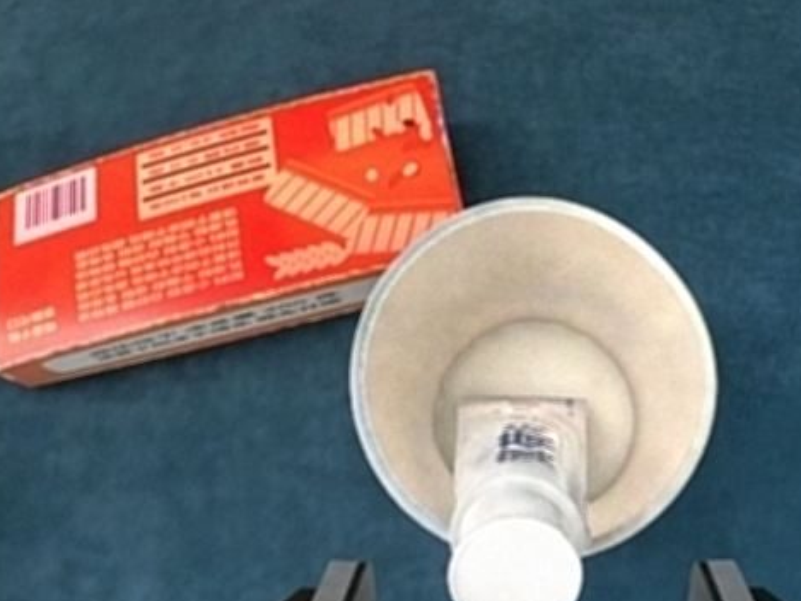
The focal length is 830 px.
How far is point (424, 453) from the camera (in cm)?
31.6
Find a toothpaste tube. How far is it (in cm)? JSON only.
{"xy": [487, 460], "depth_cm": 22.4}
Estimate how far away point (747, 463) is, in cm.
35.9
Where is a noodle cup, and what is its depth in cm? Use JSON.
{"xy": [608, 340], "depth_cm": 34.5}
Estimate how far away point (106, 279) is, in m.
0.317
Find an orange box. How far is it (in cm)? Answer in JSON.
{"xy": [62, 289], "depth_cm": 31.6}
